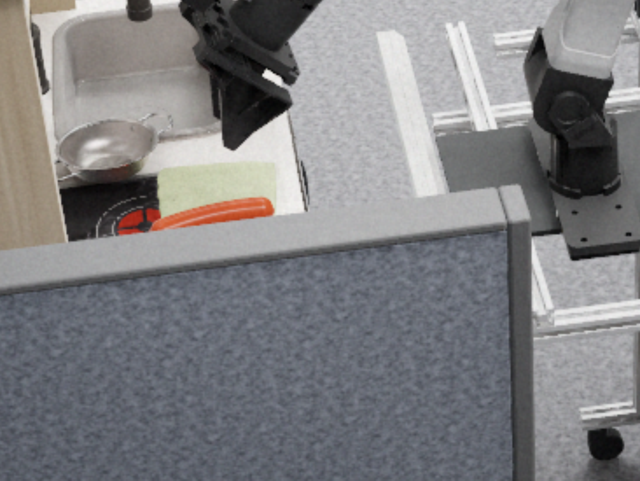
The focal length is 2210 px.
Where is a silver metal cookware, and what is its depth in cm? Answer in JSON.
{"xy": [132, 151], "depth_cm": 213.8}
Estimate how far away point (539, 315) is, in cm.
191.4
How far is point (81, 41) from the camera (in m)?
2.343
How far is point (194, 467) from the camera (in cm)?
172.6
